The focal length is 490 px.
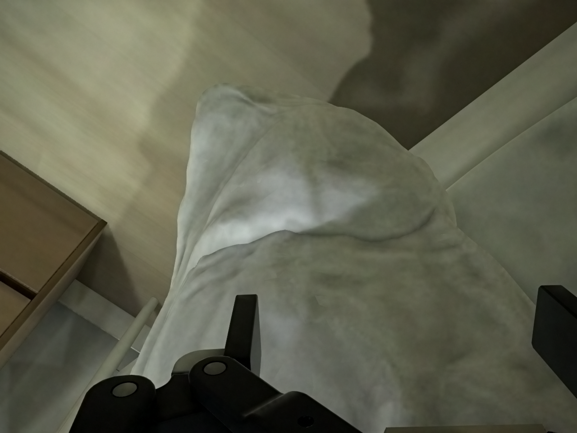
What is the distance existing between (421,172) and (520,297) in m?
0.120

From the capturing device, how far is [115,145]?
1160 mm

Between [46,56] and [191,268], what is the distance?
88.9 centimetres

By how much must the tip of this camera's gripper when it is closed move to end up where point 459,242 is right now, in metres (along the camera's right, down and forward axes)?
(0.057, -0.015, 0.095)

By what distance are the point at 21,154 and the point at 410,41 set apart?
43.45 inches

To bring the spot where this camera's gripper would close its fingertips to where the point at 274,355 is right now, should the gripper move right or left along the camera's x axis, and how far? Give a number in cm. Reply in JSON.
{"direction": "left", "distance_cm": 4.1}

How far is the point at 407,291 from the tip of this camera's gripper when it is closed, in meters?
0.073

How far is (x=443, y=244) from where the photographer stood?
0.266 m

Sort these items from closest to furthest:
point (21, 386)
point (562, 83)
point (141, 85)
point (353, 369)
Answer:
1. point (353, 369)
2. point (562, 83)
3. point (141, 85)
4. point (21, 386)

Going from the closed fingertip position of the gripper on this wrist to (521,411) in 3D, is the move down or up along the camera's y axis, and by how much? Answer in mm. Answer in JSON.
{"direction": "down", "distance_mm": 37}

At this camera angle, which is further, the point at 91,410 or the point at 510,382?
the point at 510,382

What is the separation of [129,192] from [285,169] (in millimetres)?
1054

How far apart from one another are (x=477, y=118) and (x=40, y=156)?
3.978 ft

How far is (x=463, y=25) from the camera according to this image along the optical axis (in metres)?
0.680

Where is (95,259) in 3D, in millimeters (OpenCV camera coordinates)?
(-643, 142, 1636)

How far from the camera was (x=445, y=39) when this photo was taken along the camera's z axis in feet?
2.307

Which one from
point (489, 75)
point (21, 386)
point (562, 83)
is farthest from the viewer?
point (21, 386)

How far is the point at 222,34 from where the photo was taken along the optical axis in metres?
0.834

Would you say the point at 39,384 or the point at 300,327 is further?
the point at 39,384

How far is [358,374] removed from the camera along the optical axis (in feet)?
0.676

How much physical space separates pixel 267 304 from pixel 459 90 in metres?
0.614

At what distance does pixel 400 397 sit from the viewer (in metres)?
0.186

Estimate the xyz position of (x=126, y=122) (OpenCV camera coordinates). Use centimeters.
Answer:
(-35.7, -20.8, 108.5)

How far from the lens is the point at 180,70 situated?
92.4 cm

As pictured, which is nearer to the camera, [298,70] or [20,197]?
[298,70]

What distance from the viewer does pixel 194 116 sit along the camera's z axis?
0.996 metres

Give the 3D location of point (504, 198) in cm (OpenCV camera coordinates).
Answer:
(13.5, -1.1, 30.7)
